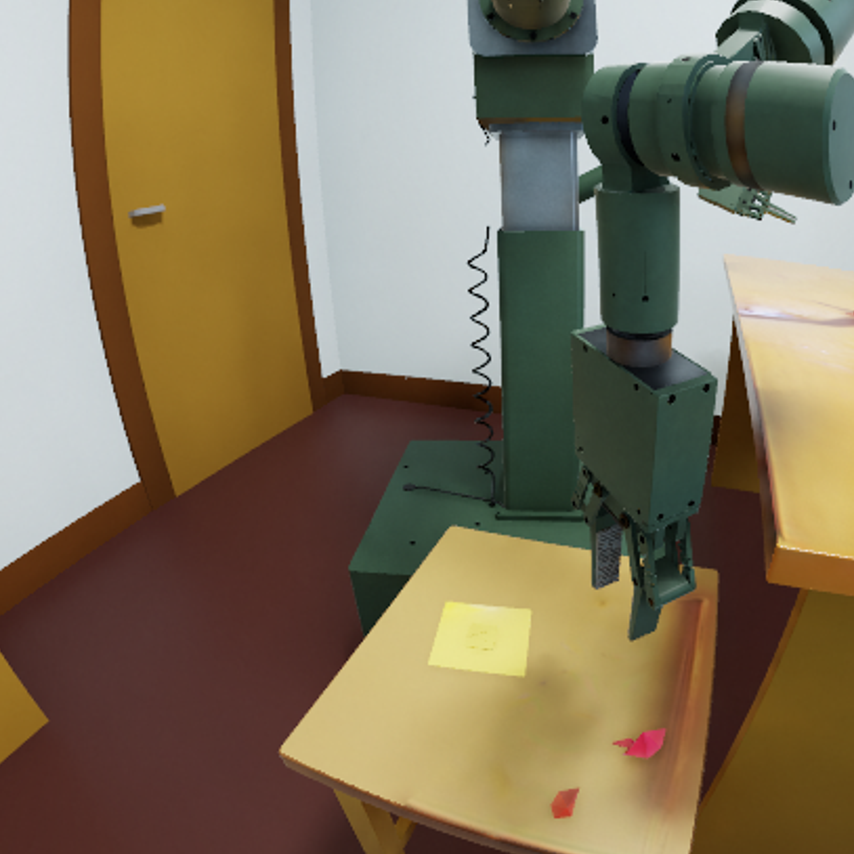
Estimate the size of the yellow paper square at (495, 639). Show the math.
Actual size ≈ 10.0 cm
Edges: (436, 633), (528, 643)
Apparent size = sqrt((528 - 436)^2 + (643 - 633)^2) = 93 px
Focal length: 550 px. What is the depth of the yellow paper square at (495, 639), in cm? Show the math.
Depth = focal length * actual size / apparent size = 550 * 10.0 / 93 = 59.1 cm
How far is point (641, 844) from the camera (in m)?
0.341
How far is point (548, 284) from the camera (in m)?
0.880
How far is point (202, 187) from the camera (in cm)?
166.6
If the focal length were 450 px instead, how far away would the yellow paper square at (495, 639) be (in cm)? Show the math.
Depth = focal length * actual size / apparent size = 450 * 10.0 / 93 = 48.4 cm
